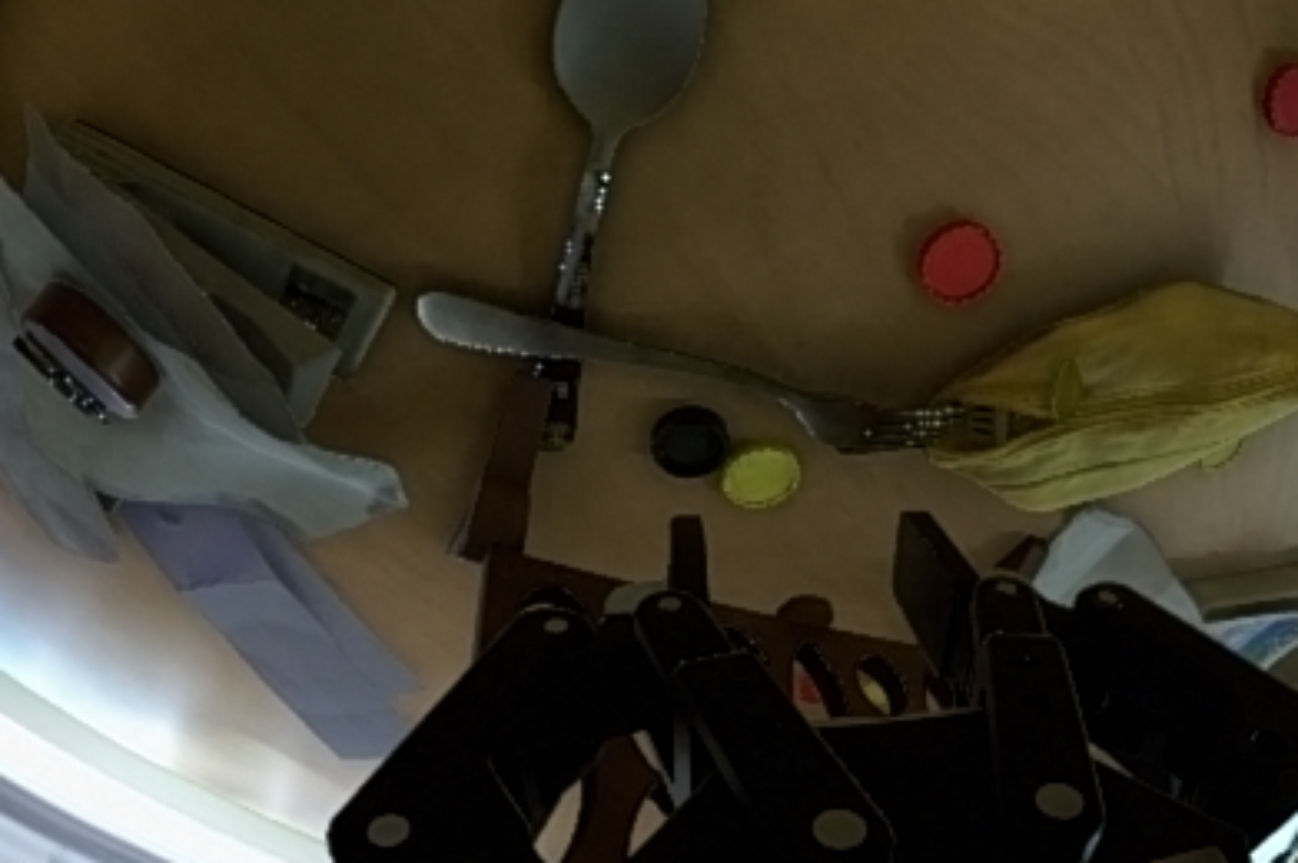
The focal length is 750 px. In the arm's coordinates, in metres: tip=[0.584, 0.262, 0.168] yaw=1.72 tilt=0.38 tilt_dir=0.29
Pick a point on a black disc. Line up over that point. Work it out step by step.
Black disc: pixel (695, 426)
Spot straight below the gripper: (731, 298)
Offset right in the picture ≈ -0.013 m
Offset up in the picture ≈ -0.053 m
Picture right, in the arm's axes = (cos(yaw), sin(yaw)) = (cos(1.72), sin(1.72)) = (-0.149, 0.989)
Picture up, in the arm's axes = (-sin(yaw), cos(yaw)) = (-0.989, -0.149)
Move = offset right × picture right + offset up × picture up = -0.013 × (-0.149, 0.989) + (-0.053) × (-0.989, -0.149) = (0.054, -0.005) m
New position = tip + move = (0.584, 0.262) + (0.054, -0.005) = (0.638, 0.257) m
Distance to move = √(0.054² + (-0.005)²) = 0.054 m
Lined up to begin with (within 0.02 m)? 0.054 ≥ 0.02, so no
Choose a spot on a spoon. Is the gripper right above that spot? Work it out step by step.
Spoon: pixel (642, 31)
Spot straight below the gripper: (731, 298)
Offset right in the picture ≈ -0.028 m
Offset up in the picture ≈ 0.094 m
Picture right, in the arm's axes = (cos(yaw), sin(yaw)) = (cos(1.72), sin(1.72)) = (-0.149, 0.989)
Picture up, in the arm's axes = (-sin(yaw), cos(yaw)) = (-0.989, -0.149)
Move = offset right × picture right + offset up × picture up = -0.028 × (-0.149, 0.989) + 0.094 × (-0.989, -0.149) = (-0.089, -0.042) m
New position = tip + move = (0.584, 0.262) + (-0.089, -0.042) = (0.495, 0.220) m
Distance to move = √((-0.089)² + (-0.042)²) = 0.098 m
Lined up (within 0.02 m)? 0.098 ≥ 0.02, so no
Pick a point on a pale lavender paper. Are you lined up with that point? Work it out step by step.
Pale lavender paper: pixel (240, 582)
Spot straight below the gripper: (731, 298)
Offset right in the picture ≈ -0.239 m
Offset up in the picture ≈ -0.132 m
Picture right, in the arm's axes = (cos(yaw), sin(yaw)) = (cos(1.72), sin(1.72)) = (-0.149, 0.989)
Picture up, in the arm's axes = (-sin(yaw), cos(yaw)) = (-0.989, -0.149)
Move = offset right × picture right + offset up × picture up = -0.239 × (-0.149, 0.989) + (-0.132) × (-0.989, -0.149) = (0.166, -0.217) m
New position = tip + move = (0.584, 0.262) + (0.166, -0.217) = (0.750, 0.045) m
Distance to move = √(0.166² + (-0.217)²) = 0.273 m
Lined up (within 0.02 m)? 0.273 ≥ 0.02, so no
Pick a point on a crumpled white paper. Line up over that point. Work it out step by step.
Crumpled white paper: pixel (180, 449)
Spot straight below the gripper: (731, 298)
Offset right in the picture ≈ -0.201 m
Offset up in the picture ≈ -0.019 m
Picture right, in the arm's axes = (cos(yaw), sin(yaw)) = (cos(1.72), sin(1.72)) = (-0.149, 0.989)
Picture up, in the arm's axes = (-sin(yaw), cos(yaw)) = (-0.989, -0.149)
Move = offset right × picture right + offset up × picture up = -0.201 × (-0.149, 0.989) + (-0.019) × (-0.989, -0.149) = (0.049, -0.196) m
New position = tip + move = (0.584, 0.262) + (0.049, -0.196) = (0.633, 0.066) m
Distance to move = √(0.049² + (-0.196)²) = 0.202 m
Lined up to begin with (within 0.02 m)? 0.202 ≥ 0.02, so no
